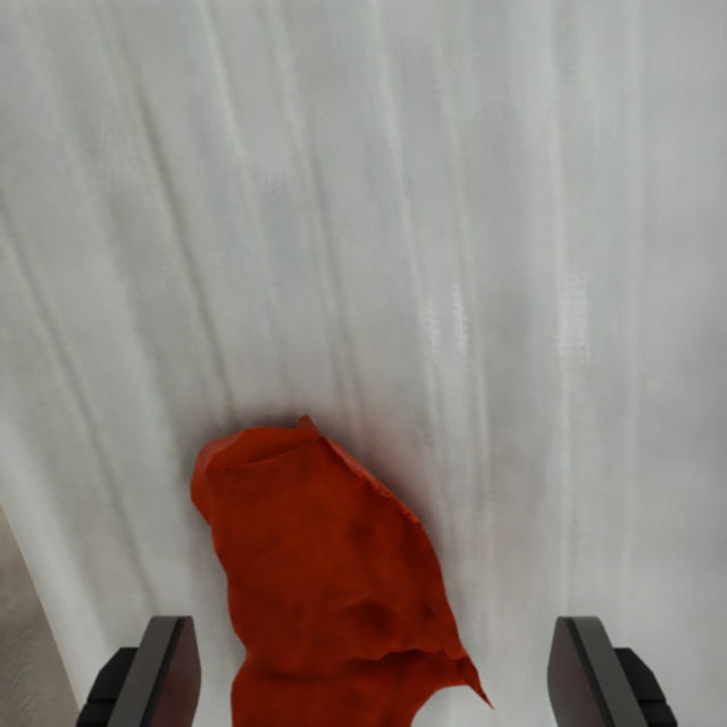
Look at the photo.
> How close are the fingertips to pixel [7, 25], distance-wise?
approximately 5.1 inches
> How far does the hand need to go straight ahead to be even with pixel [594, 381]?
approximately 1.1 inches
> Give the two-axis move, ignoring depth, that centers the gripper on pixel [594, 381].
1.8 inches to the right, 1.7 inches up
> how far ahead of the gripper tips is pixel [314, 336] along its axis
approximately 1.2 inches
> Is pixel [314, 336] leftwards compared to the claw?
yes
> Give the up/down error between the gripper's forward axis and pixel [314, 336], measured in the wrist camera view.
2.1 inches up
